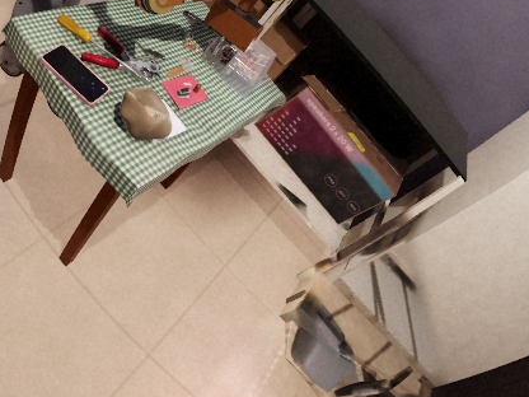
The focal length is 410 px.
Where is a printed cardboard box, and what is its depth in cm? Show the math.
Position in the image: (308, 121)
Opposite edges: (292, 97), (381, 203)
Apparent span = √((381 - 292)² + (203 - 97)²) = 138 px
Real span ≈ 61.4 cm
Distance = focal length · real span / apparent span = 410 · 61.4 / 138 = 182.4 cm
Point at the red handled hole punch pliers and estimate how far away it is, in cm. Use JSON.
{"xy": [108, 62], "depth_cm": 91.1}
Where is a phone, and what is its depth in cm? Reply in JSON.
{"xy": [76, 76], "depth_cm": 83.0}
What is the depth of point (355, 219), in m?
2.344
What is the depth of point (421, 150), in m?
2.028
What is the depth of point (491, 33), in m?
1.676
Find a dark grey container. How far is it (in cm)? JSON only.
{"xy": [327, 368], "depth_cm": 165.4}
